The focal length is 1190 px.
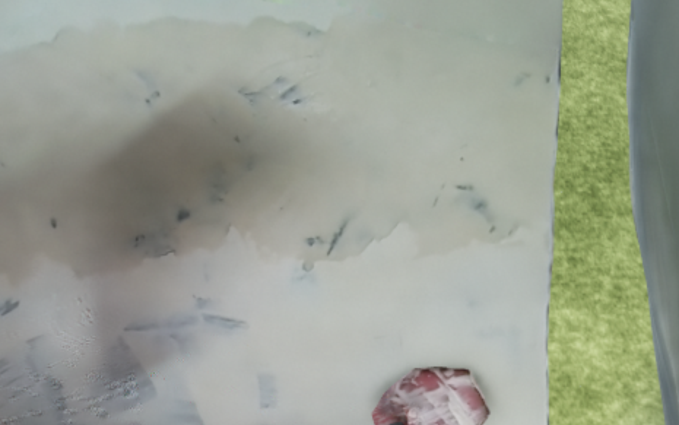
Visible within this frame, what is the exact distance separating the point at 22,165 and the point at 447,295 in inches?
17.70

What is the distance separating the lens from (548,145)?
1163 mm

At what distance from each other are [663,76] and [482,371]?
45.8cm

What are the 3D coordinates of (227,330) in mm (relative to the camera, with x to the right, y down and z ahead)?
(-120, 127, 1283)

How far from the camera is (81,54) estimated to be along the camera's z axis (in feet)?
3.73

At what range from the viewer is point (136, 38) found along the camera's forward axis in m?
1.13

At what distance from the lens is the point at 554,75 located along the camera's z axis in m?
1.13

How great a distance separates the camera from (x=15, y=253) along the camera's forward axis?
124.3 centimetres

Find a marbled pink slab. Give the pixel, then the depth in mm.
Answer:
(435, 419), 1285 mm

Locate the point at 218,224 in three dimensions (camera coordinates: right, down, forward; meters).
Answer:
(-0.123, 0.012, 1.221)

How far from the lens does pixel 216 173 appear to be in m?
1.19

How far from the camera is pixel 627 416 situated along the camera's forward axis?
3.12m

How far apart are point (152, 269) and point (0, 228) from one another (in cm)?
15.7

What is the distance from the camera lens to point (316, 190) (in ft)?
3.93
